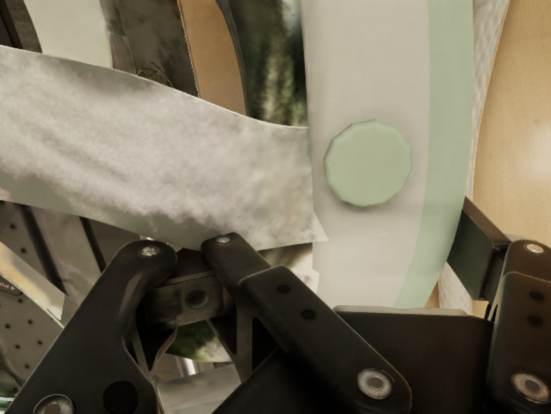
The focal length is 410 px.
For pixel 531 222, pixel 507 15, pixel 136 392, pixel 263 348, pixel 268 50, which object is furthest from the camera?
pixel 531 222

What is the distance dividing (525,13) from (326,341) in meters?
0.21

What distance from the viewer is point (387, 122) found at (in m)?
0.12

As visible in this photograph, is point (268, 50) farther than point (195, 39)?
No

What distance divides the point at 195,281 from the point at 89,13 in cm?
8.6

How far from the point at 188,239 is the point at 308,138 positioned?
45mm

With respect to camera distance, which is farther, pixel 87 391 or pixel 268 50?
pixel 268 50

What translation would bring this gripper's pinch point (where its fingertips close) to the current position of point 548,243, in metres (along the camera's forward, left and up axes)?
(0.077, -0.133, -0.023)

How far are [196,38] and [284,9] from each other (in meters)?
0.12

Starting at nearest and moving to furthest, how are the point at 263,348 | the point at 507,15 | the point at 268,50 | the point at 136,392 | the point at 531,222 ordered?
1. the point at 136,392
2. the point at 263,348
3. the point at 268,50
4. the point at 507,15
5. the point at 531,222

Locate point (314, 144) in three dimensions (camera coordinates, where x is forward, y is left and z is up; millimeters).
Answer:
(118, -11, 18)

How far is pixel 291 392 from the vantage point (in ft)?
0.23

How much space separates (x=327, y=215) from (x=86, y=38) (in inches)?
3.75

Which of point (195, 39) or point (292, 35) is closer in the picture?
point (292, 35)

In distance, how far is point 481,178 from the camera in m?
0.23

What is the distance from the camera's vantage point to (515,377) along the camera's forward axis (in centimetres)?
6.6

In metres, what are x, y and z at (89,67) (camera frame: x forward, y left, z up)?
(0.093, 0.042, 0.031)

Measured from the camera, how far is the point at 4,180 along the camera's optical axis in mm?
102

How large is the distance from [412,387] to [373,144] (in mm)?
65

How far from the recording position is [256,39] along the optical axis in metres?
0.11

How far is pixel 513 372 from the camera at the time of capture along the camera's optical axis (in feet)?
0.22

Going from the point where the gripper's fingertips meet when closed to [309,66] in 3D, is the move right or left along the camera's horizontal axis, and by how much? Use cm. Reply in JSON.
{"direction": "left", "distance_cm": 1.8}

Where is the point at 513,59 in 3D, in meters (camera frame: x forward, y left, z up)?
(0.211, -0.123, 0.076)

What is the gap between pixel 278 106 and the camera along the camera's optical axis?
4.71 inches

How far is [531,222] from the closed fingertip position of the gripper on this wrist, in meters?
0.14

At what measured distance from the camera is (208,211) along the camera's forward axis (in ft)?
0.35

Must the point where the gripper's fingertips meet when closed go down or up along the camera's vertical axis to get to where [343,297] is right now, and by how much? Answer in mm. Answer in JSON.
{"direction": "down", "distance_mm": 34}
